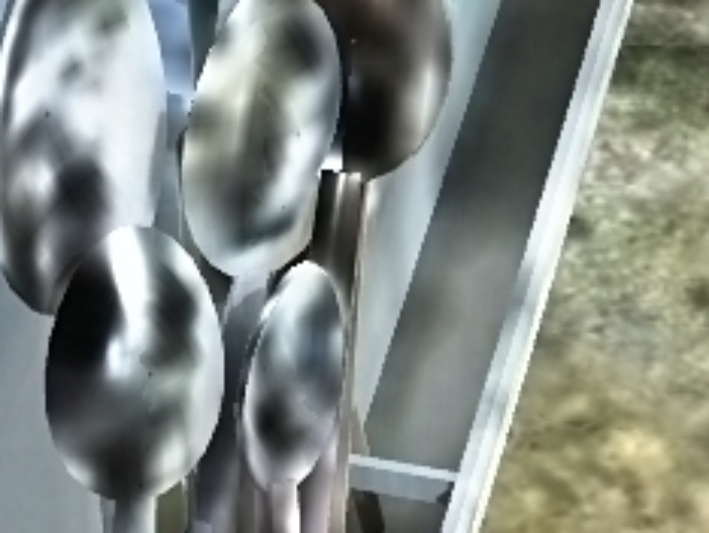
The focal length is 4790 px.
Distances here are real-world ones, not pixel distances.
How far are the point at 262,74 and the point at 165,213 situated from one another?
0.265m

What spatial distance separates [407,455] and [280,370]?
15.6 cm

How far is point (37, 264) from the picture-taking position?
705 millimetres

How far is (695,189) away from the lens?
1.000 m

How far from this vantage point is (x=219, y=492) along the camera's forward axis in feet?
2.417

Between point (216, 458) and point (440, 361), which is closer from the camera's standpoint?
point (216, 458)

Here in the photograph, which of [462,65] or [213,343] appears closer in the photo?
[213,343]

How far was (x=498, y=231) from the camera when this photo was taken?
3.020 feet

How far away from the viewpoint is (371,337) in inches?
34.83

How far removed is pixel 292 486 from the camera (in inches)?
28.42

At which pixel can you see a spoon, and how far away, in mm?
(398,65), 719 mm

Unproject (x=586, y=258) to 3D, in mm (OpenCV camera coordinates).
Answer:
(48, -2, 985)

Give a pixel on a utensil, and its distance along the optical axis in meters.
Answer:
(98, 152), 0.714 meters

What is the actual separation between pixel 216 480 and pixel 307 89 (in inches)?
2.55

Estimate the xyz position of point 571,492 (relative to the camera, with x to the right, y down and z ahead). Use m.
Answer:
(0.042, 0.044, 0.936)

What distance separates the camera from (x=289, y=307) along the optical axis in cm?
71.8

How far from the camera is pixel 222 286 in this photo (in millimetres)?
748

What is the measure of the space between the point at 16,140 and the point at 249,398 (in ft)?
0.177

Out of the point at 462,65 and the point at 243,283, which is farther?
the point at 462,65
